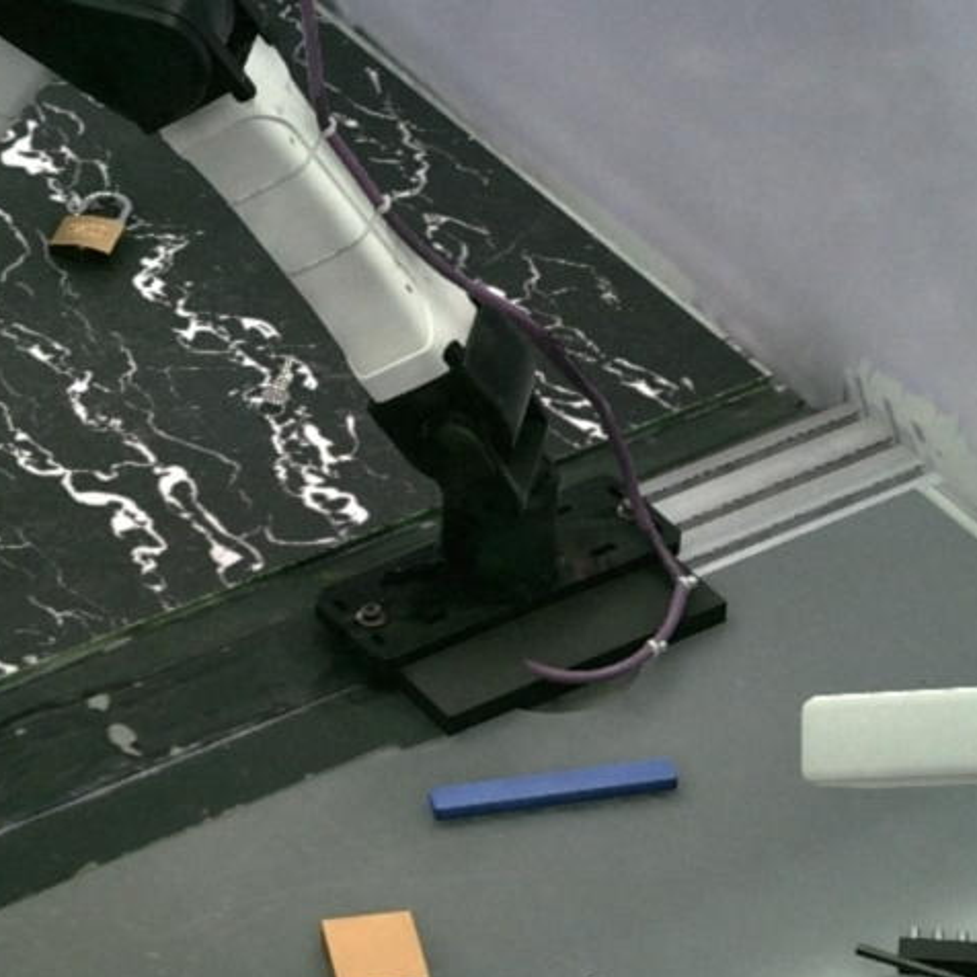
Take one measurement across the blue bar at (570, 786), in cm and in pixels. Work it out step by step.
Real size ≈ 13.1 cm
Endpoints: (429, 805), (677, 773)
Size in pixels = √((677 - 429)² + (805 - 773)²) = 250 px
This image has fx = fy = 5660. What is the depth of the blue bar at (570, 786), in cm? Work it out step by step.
Depth = focal length · real size / size in pixels = 5660 · 13.1 / 250 = 296.6 cm
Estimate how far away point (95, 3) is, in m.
2.81
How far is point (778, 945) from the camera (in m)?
2.83
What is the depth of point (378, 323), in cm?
291.4
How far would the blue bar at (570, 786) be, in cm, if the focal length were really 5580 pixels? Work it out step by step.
Depth = focal length · real size / size in pixels = 5580 · 13.1 / 250 = 292.4 cm
